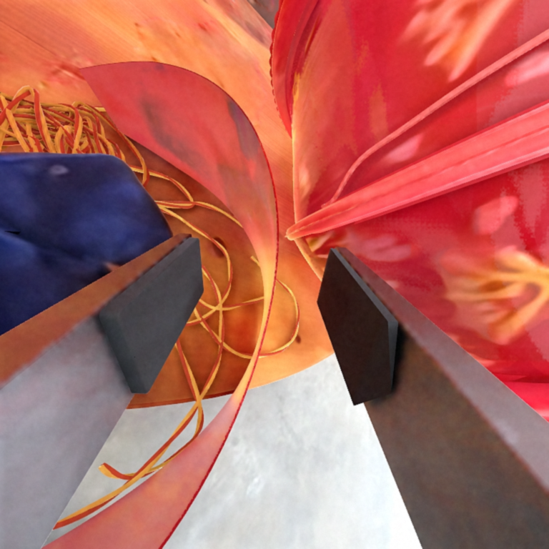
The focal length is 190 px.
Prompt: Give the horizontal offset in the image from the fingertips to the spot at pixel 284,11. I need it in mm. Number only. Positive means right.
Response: +15

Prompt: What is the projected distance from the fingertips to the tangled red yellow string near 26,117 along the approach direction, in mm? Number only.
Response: 120

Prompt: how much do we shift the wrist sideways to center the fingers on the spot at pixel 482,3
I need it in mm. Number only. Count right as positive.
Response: +88

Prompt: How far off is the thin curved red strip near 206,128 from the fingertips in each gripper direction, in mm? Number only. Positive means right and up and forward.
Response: -45, +63, +120

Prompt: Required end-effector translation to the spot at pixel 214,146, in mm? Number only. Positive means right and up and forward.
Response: -43, +52, +126

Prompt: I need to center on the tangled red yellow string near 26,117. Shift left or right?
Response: left

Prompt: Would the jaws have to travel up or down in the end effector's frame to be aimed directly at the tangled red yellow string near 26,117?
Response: up

